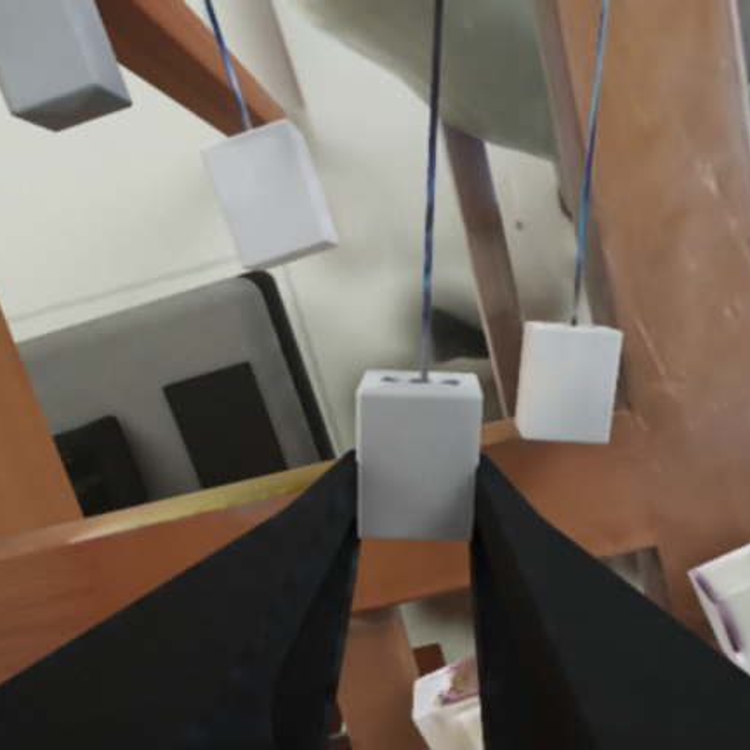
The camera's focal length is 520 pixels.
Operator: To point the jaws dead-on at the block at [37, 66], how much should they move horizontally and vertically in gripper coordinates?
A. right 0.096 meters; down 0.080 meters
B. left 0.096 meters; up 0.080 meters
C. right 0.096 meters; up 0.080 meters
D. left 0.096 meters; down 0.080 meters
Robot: B. left 0.096 meters; up 0.080 meters
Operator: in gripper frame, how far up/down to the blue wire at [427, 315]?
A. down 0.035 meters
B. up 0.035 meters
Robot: B. up 0.035 meters
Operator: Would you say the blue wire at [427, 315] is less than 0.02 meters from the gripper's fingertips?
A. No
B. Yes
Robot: A. No
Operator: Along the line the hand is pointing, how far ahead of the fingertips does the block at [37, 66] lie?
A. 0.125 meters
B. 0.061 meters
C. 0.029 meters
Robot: B. 0.061 meters
